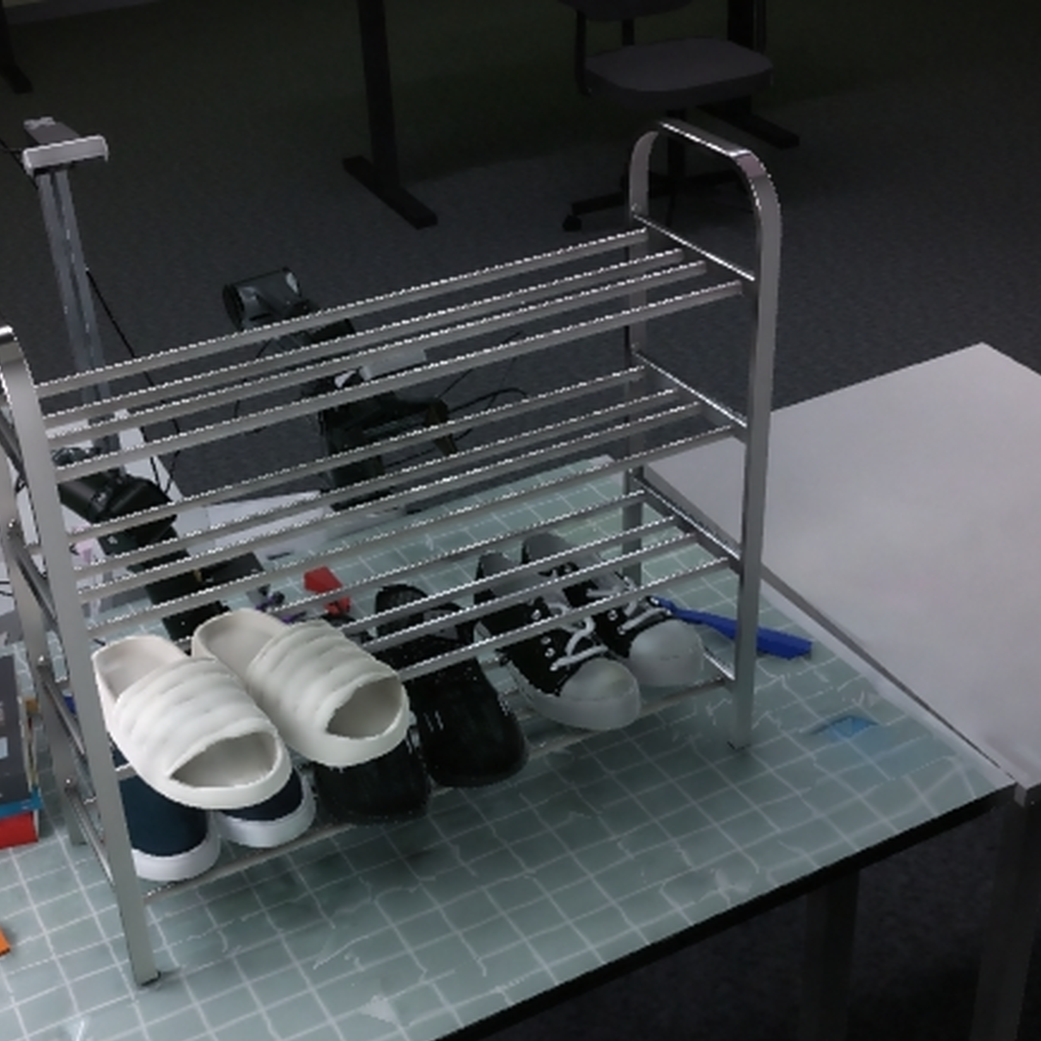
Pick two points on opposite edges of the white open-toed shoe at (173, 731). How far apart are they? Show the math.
Real size ≈ 11.0 cm
Edge pixels: (131, 765), (236, 682)
Size in the image = √((236 − 131)² + (765 − 682)²) = 134 px
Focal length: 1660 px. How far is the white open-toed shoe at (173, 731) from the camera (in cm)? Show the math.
Depth = focal length × real size / size in the image = 1660 × 11.0 / 134 = 136.3 cm
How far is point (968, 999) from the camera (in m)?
2.382
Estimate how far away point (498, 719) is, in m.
1.577
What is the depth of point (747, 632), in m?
1.628
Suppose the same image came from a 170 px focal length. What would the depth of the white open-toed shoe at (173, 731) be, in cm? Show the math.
Depth = focal length × real size / size in the image = 170 × 11.0 / 134 = 14.0 cm
